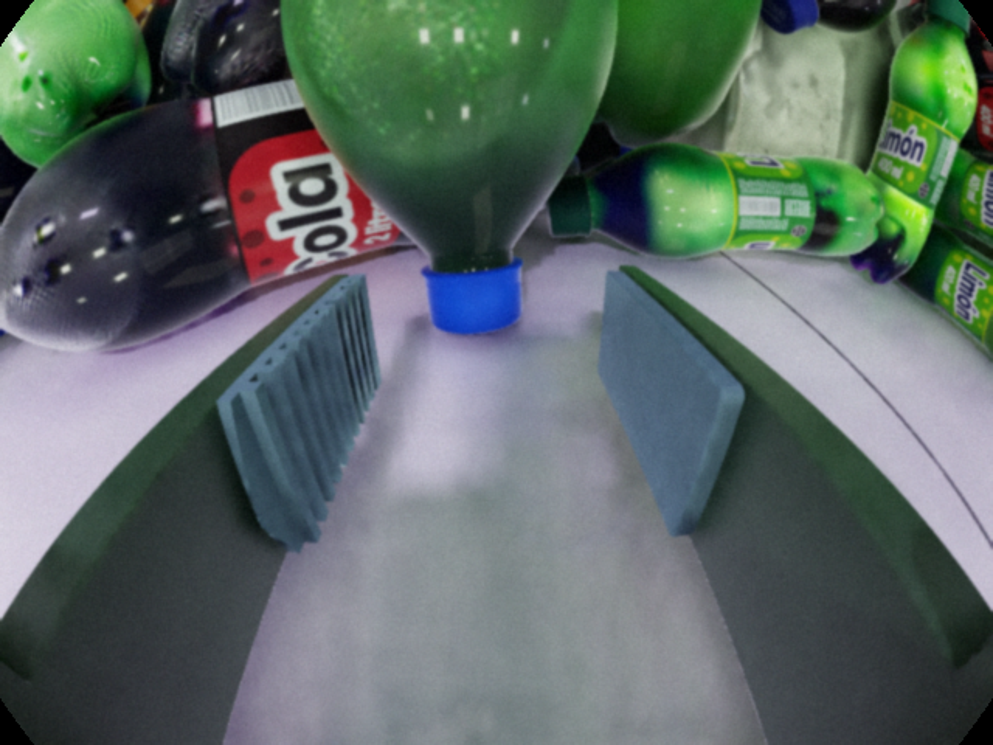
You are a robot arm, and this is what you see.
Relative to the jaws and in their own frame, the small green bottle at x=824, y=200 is 165 millimetres right, 36 millimetres up and 86 millimetres forward.
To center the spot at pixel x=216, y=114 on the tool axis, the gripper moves 96 millimetres left and 63 millimetres up.
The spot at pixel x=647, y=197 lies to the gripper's right.
